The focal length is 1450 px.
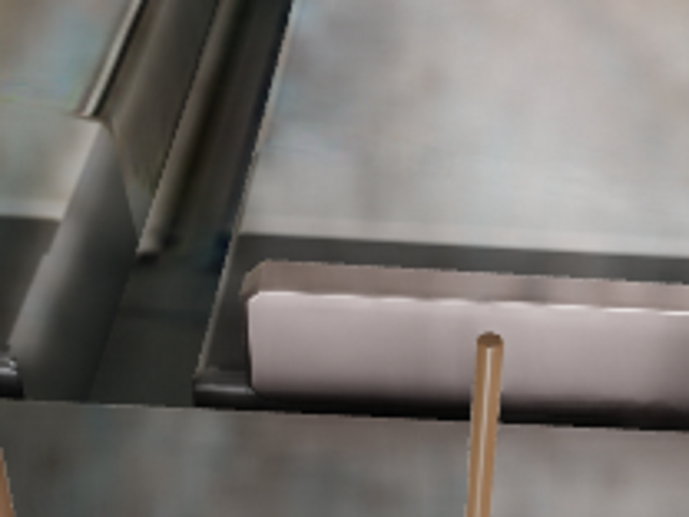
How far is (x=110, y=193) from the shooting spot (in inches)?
11.31

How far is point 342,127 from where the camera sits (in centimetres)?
28.4

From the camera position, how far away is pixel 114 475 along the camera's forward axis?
208mm

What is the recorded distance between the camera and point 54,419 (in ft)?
0.712

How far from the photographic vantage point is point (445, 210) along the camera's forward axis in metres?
0.262

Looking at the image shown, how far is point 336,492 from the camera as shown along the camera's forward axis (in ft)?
0.670

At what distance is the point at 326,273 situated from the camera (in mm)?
219

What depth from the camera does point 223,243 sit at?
0.317 meters

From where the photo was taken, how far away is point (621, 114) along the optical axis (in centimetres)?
28.8
